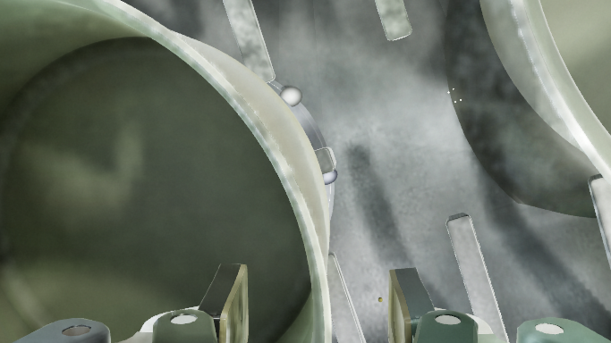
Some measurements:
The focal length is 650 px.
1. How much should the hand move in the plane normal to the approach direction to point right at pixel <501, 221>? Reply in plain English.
Move the gripper 89 millimetres right and 16 millimetres down.
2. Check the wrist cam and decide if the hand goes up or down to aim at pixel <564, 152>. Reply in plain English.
Move the hand up.
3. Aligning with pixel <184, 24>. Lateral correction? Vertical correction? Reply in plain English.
69 millimetres left and 81 millimetres up.
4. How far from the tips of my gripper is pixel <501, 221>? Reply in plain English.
Around 171 millimetres to pixel <501, 221>.
